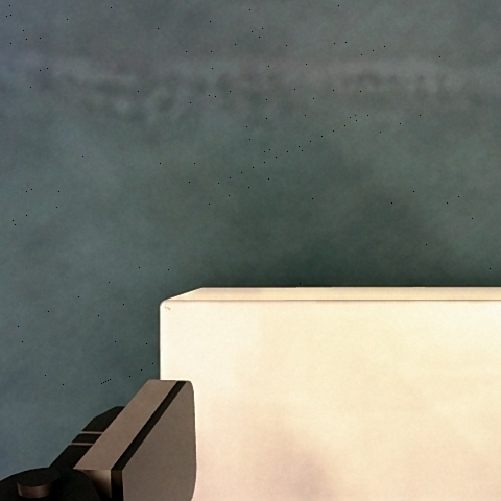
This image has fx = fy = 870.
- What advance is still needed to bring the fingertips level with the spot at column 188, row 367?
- 5.6 cm
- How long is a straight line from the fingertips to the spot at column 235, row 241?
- 10.9 cm
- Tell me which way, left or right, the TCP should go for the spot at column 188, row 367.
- left
